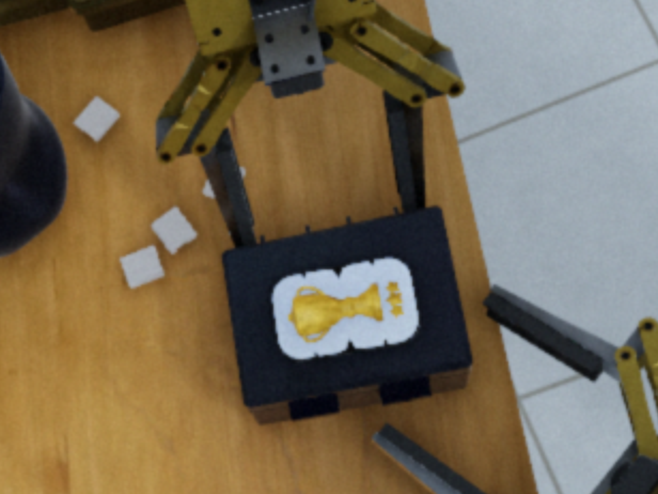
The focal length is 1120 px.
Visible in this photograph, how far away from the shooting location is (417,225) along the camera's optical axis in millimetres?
613

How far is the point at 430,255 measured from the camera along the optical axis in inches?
23.89

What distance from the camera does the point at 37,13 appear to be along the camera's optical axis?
72.8 centimetres

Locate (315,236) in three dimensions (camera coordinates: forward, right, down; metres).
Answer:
(0.615, -0.008, -0.005)

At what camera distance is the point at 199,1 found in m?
0.511

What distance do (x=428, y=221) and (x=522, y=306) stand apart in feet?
0.218

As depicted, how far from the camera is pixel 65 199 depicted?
0.689 m

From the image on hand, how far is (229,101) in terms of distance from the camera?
554 mm

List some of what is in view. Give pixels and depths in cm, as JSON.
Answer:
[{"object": "black trophy box", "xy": [291, 330], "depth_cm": 59.5}]

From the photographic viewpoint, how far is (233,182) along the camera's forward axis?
595mm

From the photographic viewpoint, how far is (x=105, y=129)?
2.305 ft

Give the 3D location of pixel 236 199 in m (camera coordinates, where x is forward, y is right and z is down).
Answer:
(0.602, -0.050, -0.025)
